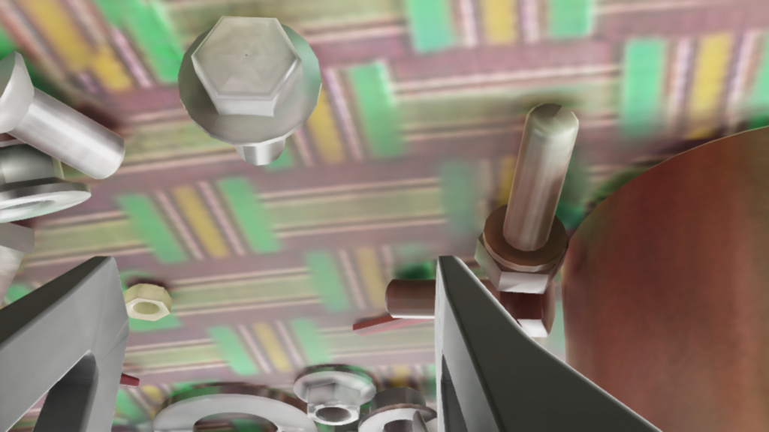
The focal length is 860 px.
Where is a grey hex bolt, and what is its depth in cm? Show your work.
Pixel: (257, 58)
Edge pixels: (195, 39), (304, 124)
Size in the image = sqrt((304 - 195)**2 + (124 - 39)**2) = 138 px
Real size ~ 2.5 cm
Distance = focal length * real size / size in the image = 860 * 2.5 / 138 = 15.6 cm
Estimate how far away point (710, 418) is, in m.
0.147
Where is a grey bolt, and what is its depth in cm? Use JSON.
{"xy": [34, 120], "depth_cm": 16.4}
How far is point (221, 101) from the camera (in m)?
0.142
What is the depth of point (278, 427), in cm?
29.9
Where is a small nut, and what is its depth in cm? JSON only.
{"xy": [158, 304], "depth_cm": 23.1}
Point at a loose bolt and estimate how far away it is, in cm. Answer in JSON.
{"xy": [511, 233], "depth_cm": 19.1}
